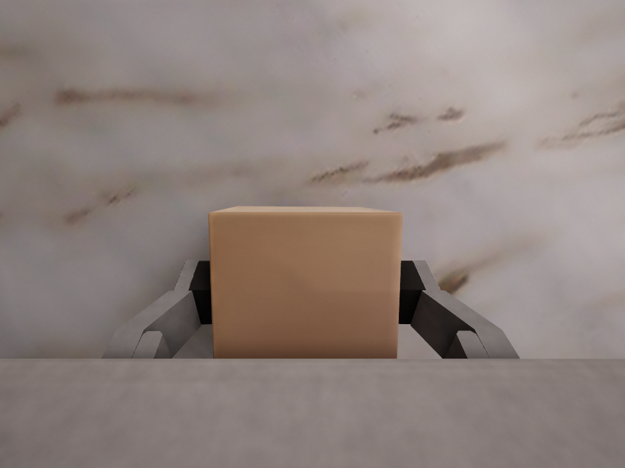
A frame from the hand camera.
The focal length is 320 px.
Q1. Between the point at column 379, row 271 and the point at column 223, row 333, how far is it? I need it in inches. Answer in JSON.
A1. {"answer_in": 2.1}

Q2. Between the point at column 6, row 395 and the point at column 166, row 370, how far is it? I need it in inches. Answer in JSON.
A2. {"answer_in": 1.3}

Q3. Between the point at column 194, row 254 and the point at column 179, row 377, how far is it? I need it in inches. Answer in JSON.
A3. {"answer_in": 4.4}

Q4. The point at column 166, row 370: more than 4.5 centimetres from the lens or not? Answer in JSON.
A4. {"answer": true}

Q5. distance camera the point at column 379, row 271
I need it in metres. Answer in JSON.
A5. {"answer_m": 0.102}

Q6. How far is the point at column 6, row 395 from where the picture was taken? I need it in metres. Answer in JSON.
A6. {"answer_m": 0.065}

